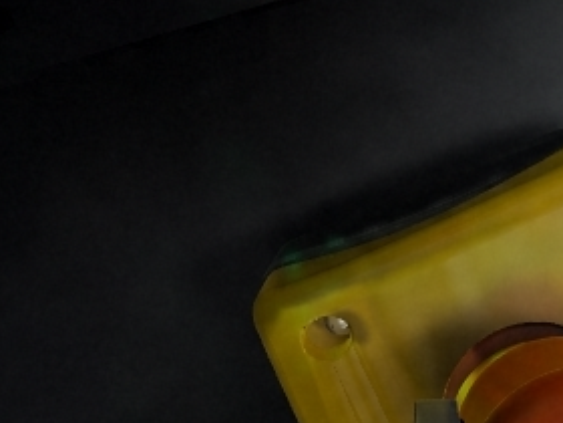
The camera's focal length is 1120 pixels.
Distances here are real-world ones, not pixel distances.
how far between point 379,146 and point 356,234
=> 4 centimetres.
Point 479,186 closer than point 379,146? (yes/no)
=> Yes.
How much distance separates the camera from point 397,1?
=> 25 centimetres.
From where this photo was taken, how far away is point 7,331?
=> 26 centimetres.
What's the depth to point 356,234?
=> 21 centimetres.
